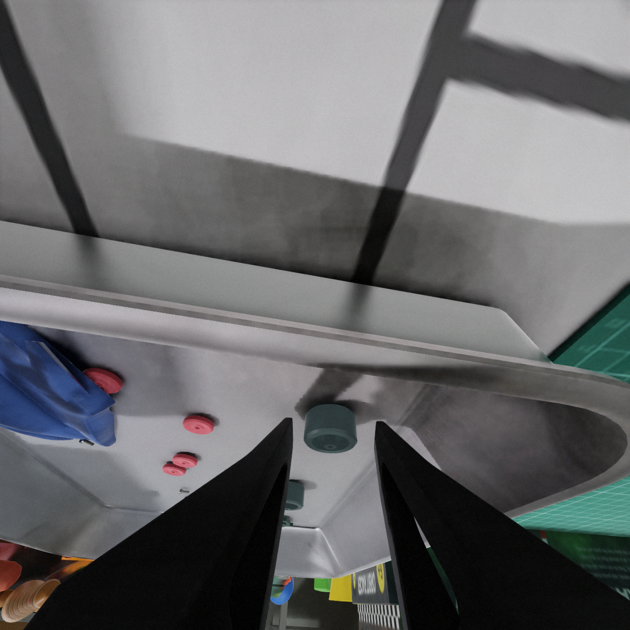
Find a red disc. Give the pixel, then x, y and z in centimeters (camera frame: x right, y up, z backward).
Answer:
[115, 385], at (-7.5, -2.6, -9.5)

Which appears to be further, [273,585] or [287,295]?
[273,585]

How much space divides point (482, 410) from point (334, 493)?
5.69 inches

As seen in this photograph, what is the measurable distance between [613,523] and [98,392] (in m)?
0.350

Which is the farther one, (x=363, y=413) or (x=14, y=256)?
(x=363, y=413)

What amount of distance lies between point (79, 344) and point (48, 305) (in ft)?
0.251

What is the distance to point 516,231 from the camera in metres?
0.057

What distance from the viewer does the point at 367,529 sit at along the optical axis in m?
0.156

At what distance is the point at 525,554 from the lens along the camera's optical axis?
40mm

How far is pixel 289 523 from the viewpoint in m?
0.227

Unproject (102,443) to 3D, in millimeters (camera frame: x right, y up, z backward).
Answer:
(-106, -64, -126)

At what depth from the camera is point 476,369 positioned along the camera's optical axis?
0.109ft

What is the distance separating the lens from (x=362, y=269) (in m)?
0.065

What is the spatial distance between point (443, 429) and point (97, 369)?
0.129 meters

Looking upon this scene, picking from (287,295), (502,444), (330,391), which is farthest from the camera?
(330,391)

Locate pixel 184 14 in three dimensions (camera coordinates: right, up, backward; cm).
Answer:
(-2.0, 4.6, -3.8)

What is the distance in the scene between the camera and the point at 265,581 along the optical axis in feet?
0.226

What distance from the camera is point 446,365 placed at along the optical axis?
0.033 meters
